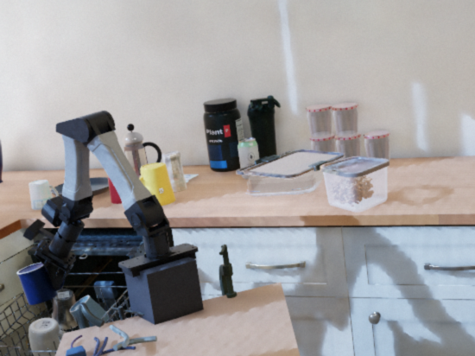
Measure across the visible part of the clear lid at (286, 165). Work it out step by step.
Physical size ≈ 31.4 cm
Opposite edges: (248, 174), (344, 153)
Size in the image = √((344 - 248)² + (174 - 153)²) = 98 px
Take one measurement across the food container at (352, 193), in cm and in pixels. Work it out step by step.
Physical size ≈ 17.0 cm
Opposite edges: (326, 193), (386, 188)
Size in the image = √((386 - 326)² + (193 - 188)²) = 60 px
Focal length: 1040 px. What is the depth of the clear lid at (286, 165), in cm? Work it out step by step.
Distance from the camera = focal length × physical size / size in the image = 1040 × 31.4 / 98 = 333.2 cm
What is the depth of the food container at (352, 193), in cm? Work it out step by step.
Distance from the camera = focal length × physical size / size in the image = 1040 × 17.0 / 60 = 294.7 cm
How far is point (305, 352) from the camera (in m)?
3.055
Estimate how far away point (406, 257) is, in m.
2.836
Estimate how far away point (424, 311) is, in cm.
286.7
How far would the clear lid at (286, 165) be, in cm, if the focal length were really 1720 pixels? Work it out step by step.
Distance from the camera = focal length × physical size / size in the image = 1720 × 31.4 / 98 = 551.1 cm
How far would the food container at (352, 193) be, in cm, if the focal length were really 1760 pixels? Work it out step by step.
Distance from the camera = focal length × physical size / size in the image = 1760 × 17.0 / 60 = 498.7 cm
